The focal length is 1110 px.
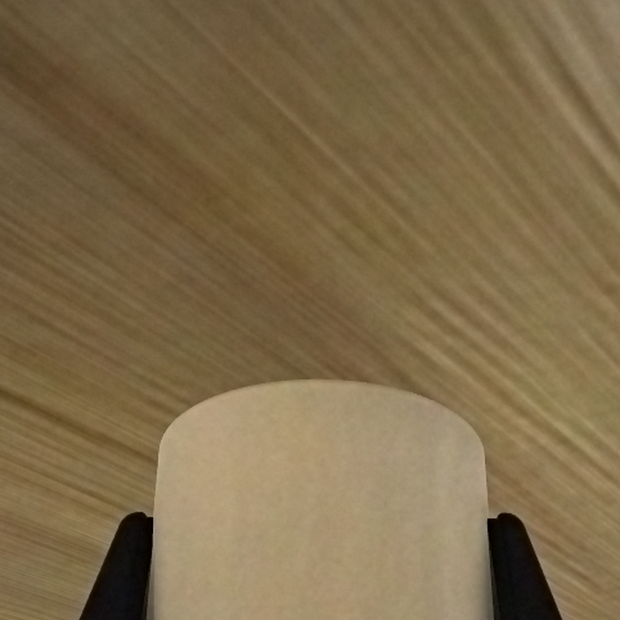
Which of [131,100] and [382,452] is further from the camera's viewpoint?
[131,100]

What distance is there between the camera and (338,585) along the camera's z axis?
0.255ft

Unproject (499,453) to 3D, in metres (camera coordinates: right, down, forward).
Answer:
(0.036, 0.028, 0.211)

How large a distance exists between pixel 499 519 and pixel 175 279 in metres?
0.080

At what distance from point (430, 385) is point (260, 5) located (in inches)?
3.41

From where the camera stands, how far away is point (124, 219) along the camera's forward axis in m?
0.148

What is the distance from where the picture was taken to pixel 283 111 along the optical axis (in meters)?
0.131

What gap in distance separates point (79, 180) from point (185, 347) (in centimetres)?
4.2

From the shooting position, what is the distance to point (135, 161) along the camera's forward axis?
0.453ft

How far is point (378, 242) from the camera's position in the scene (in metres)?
0.153

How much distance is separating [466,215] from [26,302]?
6.6cm

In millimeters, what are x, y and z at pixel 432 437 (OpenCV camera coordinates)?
(10, 10, 88)

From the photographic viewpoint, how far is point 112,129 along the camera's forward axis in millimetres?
133

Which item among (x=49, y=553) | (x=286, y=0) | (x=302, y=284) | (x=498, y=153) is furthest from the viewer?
(x=49, y=553)

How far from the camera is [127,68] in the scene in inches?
4.92

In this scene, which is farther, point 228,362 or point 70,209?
point 228,362

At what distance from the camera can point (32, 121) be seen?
0.132 m

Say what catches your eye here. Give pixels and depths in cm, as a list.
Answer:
- wooden cylinder [300, 511]: 8.1 cm
